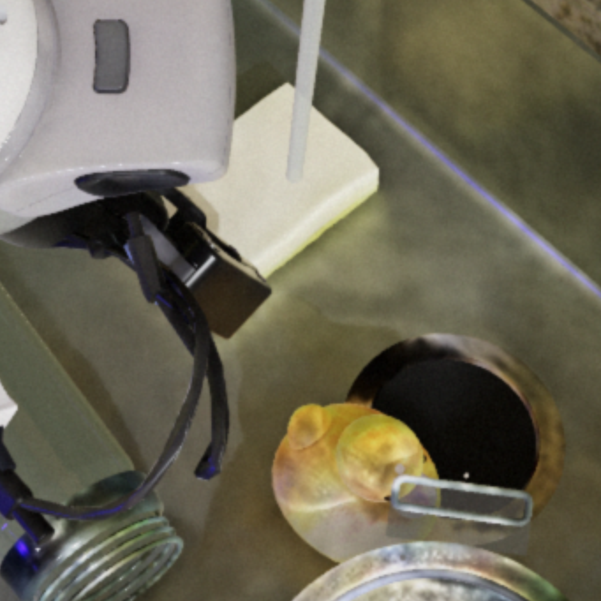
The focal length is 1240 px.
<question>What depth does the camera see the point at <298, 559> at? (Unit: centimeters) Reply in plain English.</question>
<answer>In this image, the depth of the point at <298, 559> is roughly 54.2 centimetres.</answer>
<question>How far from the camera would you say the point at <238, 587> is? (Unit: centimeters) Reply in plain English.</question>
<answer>Judging by eye, the point at <238, 587> is 53.4 centimetres from the camera.</answer>
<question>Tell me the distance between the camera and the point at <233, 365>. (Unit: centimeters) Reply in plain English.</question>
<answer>Looking through the camera, the point at <233, 365> is about 58.2 centimetres away.</answer>
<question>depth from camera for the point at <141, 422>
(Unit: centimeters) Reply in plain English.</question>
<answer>The point at <141, 422> lies at roughly 56.6 centimetres from the camera.</answer>
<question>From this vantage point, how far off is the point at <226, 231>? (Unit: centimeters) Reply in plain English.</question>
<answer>In this image, the depth of the point at <226, 231> is roughly 58.9 centimetres.</answer>
